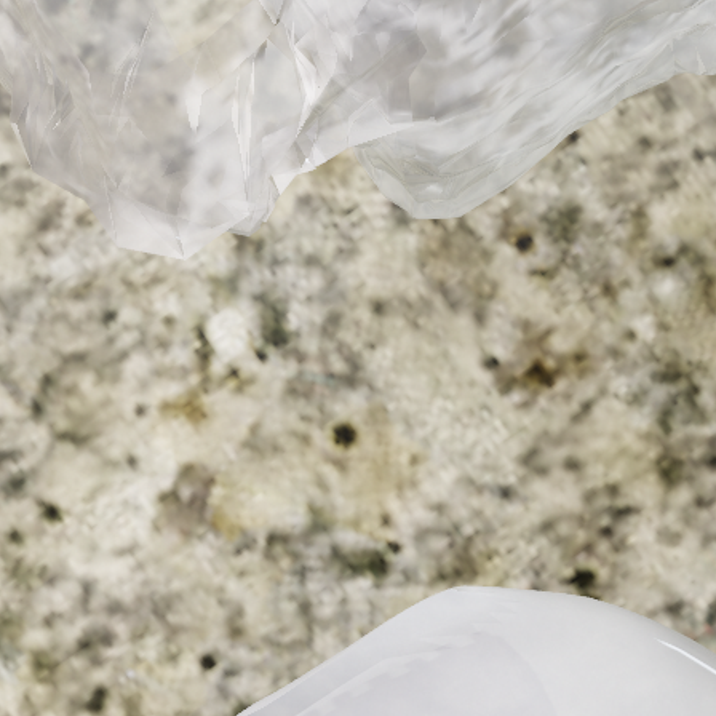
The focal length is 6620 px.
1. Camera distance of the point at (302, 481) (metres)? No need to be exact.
1.3
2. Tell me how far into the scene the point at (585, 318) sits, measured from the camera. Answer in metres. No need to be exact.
1.3
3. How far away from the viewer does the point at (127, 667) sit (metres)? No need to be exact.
1.3
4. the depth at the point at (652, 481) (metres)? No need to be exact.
1.3
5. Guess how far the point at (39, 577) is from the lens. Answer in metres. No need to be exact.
1.3
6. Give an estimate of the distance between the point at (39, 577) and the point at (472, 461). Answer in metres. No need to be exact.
0.1
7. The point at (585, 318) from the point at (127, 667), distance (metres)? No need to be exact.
0.1
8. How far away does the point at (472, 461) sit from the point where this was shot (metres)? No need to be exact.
1.3
